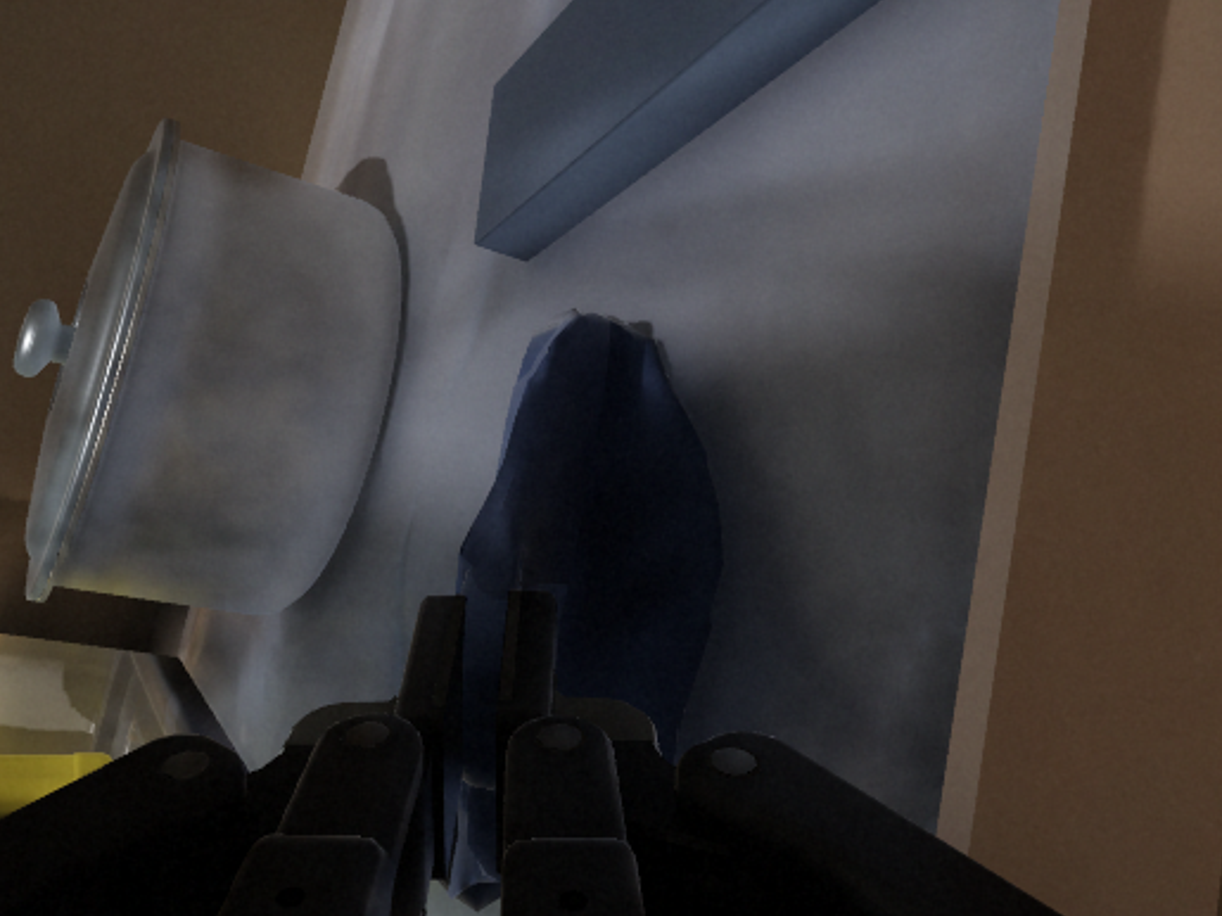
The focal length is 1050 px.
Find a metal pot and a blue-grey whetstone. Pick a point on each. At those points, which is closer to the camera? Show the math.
Metal pot: at (264, 385), depth ≈ 32.9 cm
Blue-grey whetstone: at (632, 86), depth ≈ 21.7 cm
Compare the depths: 21.7 < 32.9
Closer to the camera: blue-grey whetstone
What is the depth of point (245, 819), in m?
0.111
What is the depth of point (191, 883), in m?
0.107
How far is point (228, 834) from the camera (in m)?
0.108
